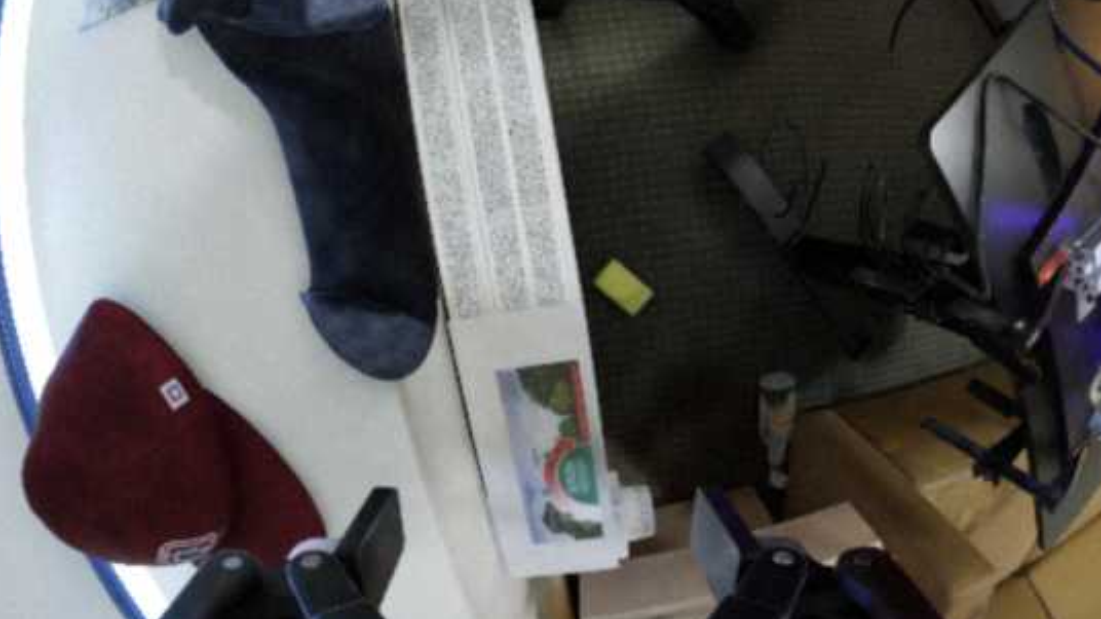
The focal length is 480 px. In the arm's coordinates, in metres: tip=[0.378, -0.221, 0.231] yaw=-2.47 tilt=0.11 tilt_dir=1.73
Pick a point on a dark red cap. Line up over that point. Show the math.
Dark red cap: at (163, 504)
Where the gripper would land: (560, 309)
Offset right in the image ≈ -0.237 m
Offset up in the image ≈ -0.073 m
Image right, in the arm's axes = (cos(yaw), sin(yaw)) = (cos(-2.47), sin(-2.47)) = (-0.783, -0.622)
Image up, in the arm's axes = (-sin(yaw), cos(yaw)) = (0.622, -0.783)
Move = offset right × image right + offset up × image up = -0.237 × (-0.783, -0.622) + (-0.073) × (0.622, -0.783) = (0.140, 0.205) m
Target = tip + move = (0.378, -0.221) + (0.140, 0.205) = (0.518, -0.016) m
Length of the move = √(0.140² + 0.205²) = 0.248 m
Lined up to begin with (within 0.02 m)? 0.248 ≥ 0.02, so no
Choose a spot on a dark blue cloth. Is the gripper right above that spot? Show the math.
Dark blue cloth: at (389, 319)
Where the gripper would land: (560, 309)
Offset right in the image ≈ -0.080 m
Offset up in the image ≈ 0.036 m (measured in the arm's xy plane; from this camera angle, the point appears below the landing spot)
Image right, in the arm's axes = (cos(yaw), sin(yaw)) = (cos(-2.47), sin(-2.47)) = (-0.783, -0.622)
Image up, in the arm's axes = (-sin(yaw), cos(yaw)) = (0.622, -0.783)
Move = offset right × image right + offset up × image up = -0.080 × (-0.783, -0.622) + 0.036 × (0.622, -0.783) = (0.085, 0.022) m
Target = tip + move = (0.378, -0.221) + (0.085, 0.022) = (0.463, -0.199) m
Length of the move = √(0.085² + 0.022²) = 0.088 m
Lined up (within 0.02 m)? 0.088 ≥ 0.02, so no
